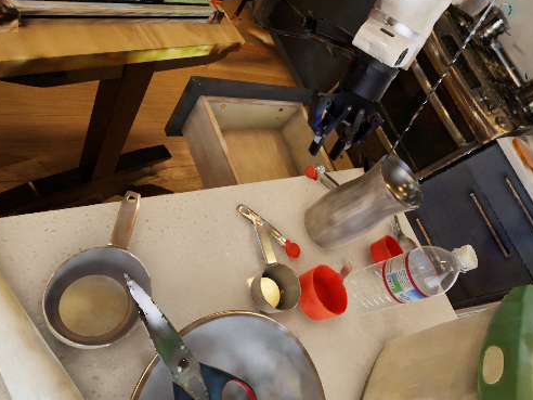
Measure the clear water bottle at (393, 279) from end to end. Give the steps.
True size ≈ 15.0 cm
Edges: (346, 292), (457, 263)
Size in the image = √((457 - 346)² + (292 - 263)²) = 115 px
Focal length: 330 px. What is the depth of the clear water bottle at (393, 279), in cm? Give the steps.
Distance = focal length × true size / size in the image = 330 × 15.0 / 115 = 43.0 cm
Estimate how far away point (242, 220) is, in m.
0.463
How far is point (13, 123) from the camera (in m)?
1.207
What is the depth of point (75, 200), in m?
1.224
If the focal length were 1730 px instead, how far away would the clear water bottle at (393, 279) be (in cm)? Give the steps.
Distance = focal length × true size / size in the image = 1730 × 15.0 / 115 = 225.7 cm
